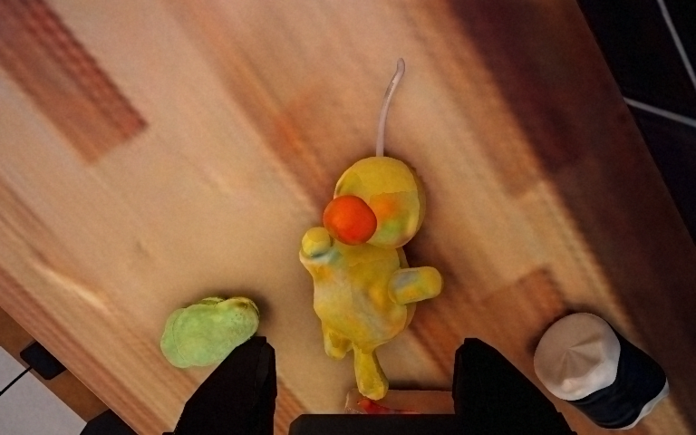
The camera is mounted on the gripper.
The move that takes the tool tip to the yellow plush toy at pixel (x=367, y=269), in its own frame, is 0cm right, 2cm up and 2cm forward.
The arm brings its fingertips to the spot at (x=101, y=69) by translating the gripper 9cm left, 8cm up and 6cm forward.
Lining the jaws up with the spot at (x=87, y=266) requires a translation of 11cm left and 0cm up.
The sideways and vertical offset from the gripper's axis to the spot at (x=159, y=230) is 8cm left and 2cm up.
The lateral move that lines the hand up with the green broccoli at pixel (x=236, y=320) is 5cm left.
